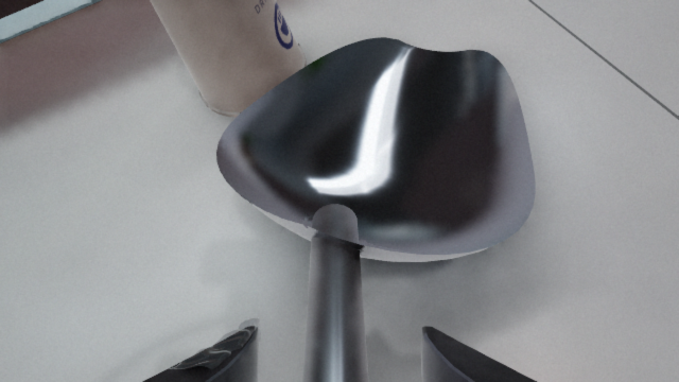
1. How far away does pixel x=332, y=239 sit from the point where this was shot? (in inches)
4.4in
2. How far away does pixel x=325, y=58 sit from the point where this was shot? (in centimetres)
19.4cm
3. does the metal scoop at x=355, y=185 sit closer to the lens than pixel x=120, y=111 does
Yes
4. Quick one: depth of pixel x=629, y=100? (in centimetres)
17.5cm
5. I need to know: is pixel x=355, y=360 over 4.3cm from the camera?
Yes
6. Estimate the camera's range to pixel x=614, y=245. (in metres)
0.145m
